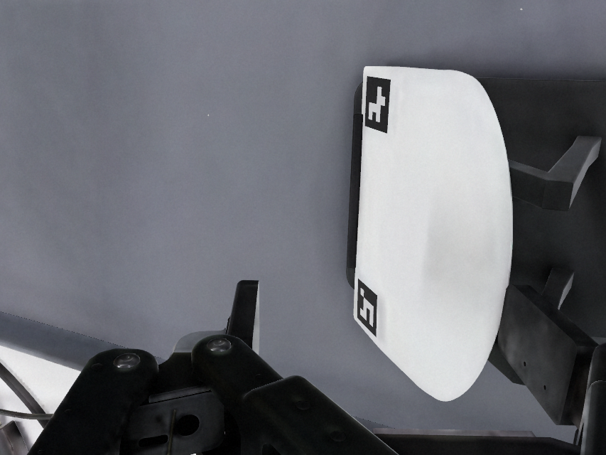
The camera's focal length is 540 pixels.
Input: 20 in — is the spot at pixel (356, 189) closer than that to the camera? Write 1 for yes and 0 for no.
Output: 1
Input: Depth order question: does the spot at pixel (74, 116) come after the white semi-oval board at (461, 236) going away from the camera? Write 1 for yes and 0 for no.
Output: 1
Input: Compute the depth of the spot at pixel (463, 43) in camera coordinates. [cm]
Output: About 21.7 cm.
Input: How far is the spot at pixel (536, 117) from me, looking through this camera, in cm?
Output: Somewhere near 21.0 cm.
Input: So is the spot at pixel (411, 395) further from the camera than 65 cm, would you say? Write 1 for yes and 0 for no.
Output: 0
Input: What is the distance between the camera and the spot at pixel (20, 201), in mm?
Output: I'd estimate 340 mm.
